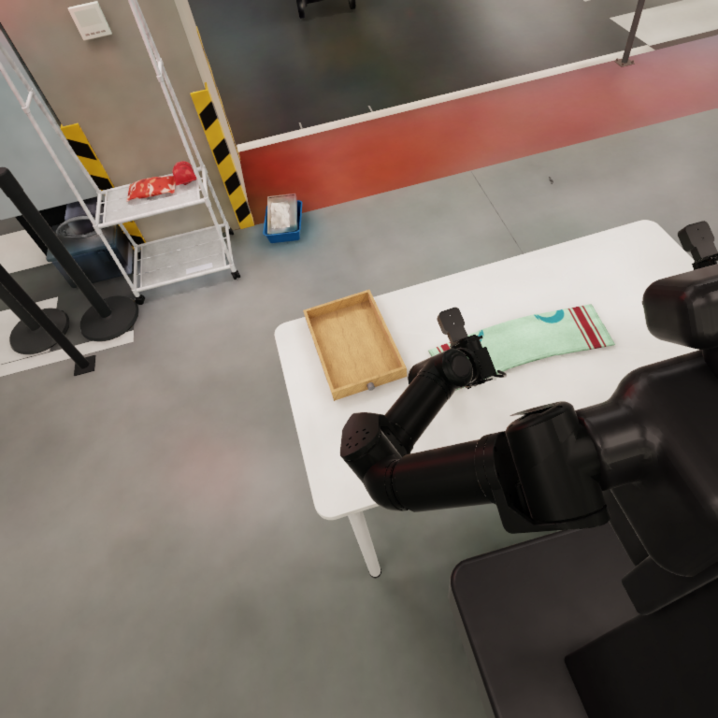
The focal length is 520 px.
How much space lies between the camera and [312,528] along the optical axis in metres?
1.941

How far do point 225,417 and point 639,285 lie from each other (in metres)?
1.673

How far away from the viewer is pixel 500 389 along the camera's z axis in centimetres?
129.0

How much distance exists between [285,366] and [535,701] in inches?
41.63

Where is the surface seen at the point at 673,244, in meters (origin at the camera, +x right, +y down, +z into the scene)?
(0.918, -0.334, 1.509)

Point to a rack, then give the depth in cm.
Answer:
(158, 68), 204.5 cm

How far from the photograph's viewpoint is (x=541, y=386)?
128.1cm

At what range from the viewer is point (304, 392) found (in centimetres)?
135.2

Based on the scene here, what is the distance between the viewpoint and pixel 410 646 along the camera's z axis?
5.492 ft

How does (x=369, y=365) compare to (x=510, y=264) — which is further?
(x=510, y=264)

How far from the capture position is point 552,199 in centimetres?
289.8

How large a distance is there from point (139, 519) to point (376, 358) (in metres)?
1.291

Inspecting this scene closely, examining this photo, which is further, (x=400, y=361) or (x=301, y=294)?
(x=301, y=294)

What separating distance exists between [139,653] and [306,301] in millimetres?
1642

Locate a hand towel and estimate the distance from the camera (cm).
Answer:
(538, 332), 136.8 cm

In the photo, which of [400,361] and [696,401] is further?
[400,361]

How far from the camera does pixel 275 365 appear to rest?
242.4 cm

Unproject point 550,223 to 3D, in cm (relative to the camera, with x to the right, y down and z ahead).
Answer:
(102.8, -72.7, 278.2)

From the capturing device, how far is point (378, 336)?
1428mm

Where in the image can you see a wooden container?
(350, 337)
